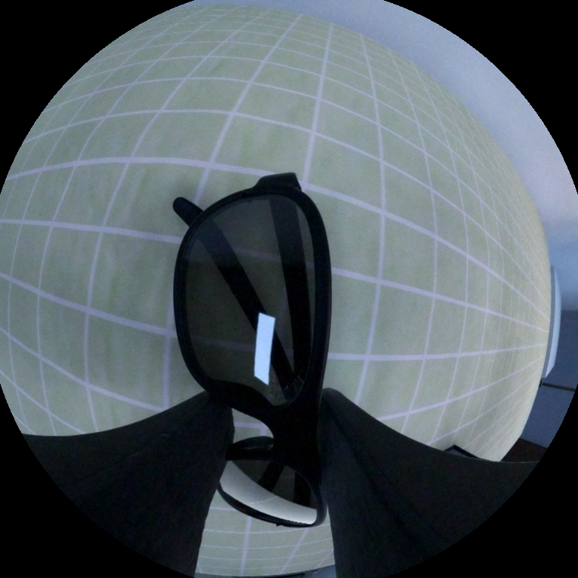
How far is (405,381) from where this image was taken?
0.341 ft

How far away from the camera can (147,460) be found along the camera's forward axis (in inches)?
0.74

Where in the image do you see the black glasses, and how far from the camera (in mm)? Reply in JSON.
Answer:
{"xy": [281, 283], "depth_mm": 46}

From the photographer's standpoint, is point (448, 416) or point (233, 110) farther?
point (448, 416)

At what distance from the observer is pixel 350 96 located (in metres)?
0.106

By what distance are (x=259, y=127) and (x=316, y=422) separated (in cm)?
12.9

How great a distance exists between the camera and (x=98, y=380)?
65mm

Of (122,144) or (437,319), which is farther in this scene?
(437,319)

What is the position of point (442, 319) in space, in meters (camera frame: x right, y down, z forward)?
(0.102, 0.020, 0.113)

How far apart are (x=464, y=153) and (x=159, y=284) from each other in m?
0.304

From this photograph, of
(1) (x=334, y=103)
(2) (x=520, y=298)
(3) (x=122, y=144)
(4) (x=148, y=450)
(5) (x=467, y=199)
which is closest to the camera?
(4) (x=148, y=450)

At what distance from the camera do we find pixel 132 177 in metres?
0.074

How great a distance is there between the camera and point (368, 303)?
9.9 cm

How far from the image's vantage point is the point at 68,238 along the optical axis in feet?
0.209

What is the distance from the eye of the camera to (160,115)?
7.5 cm

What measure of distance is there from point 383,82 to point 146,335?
27.7 centimetres

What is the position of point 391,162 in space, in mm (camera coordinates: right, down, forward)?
(68, -83, 109)

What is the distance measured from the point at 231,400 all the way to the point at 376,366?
81mm
